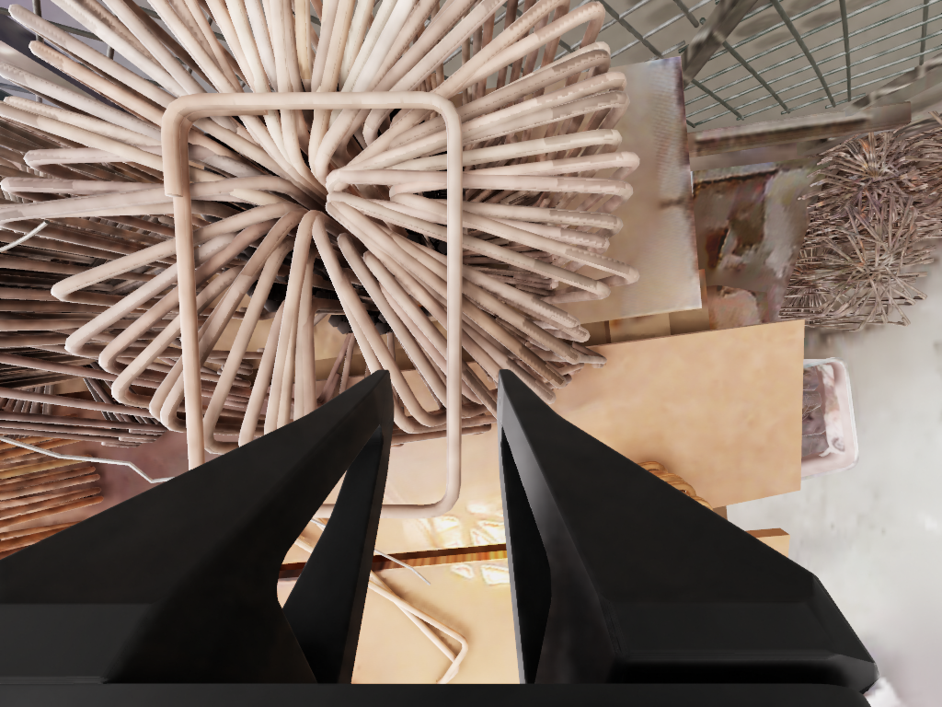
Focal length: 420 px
Are the gripper fingertips closer than 15 centimetres to the thin grey wire at 21,443? no
Which way, and how far, should the hand shift sideways to be centered on pixel 573,240? right 4.4 centimetres
How far forward is pixel 396,198, measured from the fingertips along where the gripper points? ~7.2 centimetres
From the wrist camera view, how far is pixel 155,48 from the fingertips? ~15.8 centimetres
Along the approach direction, how far is pixel 573,240 past the fingertips? ~6.7 centimetres
Is it a move to the right to line the TCP up with pixel 396,198? no
